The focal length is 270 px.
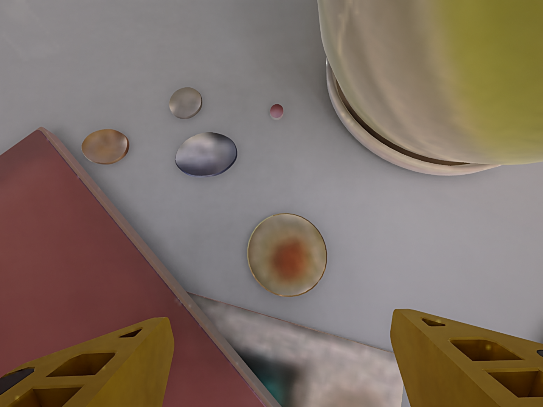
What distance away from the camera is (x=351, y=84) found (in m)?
0.12

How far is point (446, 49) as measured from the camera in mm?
74

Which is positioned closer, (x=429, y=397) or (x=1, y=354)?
(x=429, y=397)

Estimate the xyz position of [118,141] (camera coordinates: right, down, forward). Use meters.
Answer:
(-0.098, -0.040, 0.174)

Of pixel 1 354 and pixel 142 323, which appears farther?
pixel 1 354

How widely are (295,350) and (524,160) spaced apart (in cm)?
13.4

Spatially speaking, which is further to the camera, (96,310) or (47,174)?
(47,174)

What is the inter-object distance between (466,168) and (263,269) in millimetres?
126

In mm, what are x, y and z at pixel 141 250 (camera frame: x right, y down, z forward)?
(-68, 25, 143)

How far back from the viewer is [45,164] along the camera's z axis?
156 mm

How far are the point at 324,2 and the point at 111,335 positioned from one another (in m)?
0.14

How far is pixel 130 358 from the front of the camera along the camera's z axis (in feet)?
0.21

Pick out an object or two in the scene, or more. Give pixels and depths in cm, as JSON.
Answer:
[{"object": "small grey-beige disc", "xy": [186, 98], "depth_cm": 18.2}, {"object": "amber-brown oval disc", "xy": [110, 140], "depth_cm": 17.4}, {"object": "round beige orange disc", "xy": [274, 255], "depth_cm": 15.3}]

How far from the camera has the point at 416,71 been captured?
86 mm

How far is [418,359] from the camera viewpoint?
0.07 metres

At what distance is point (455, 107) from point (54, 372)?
132 millimetres

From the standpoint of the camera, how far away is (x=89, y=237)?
144 mm

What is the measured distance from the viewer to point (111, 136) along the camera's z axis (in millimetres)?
175
